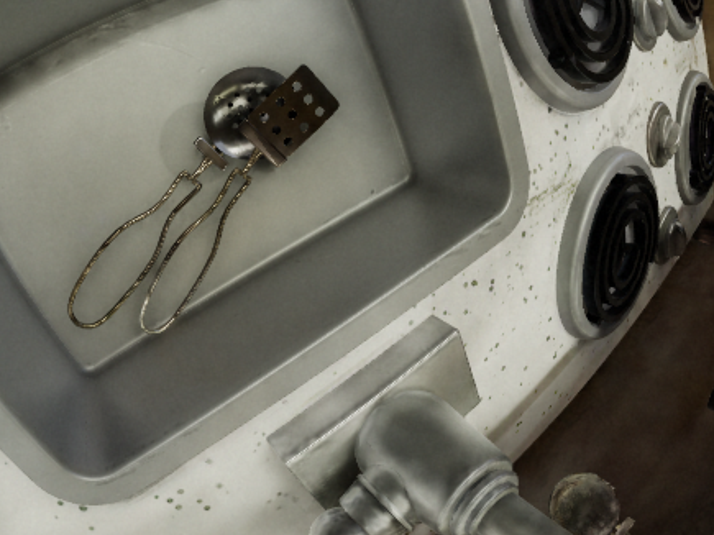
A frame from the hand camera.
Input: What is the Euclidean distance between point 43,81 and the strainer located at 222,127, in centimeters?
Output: ~8.6 cm
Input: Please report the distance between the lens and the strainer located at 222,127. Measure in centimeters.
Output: ~19.2 cm
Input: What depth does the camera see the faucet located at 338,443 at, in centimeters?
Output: ~16.7 cm
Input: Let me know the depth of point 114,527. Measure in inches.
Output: ~5.6 in
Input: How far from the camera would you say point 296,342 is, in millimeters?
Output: ~170 mm
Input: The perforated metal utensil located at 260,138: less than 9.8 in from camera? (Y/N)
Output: Y
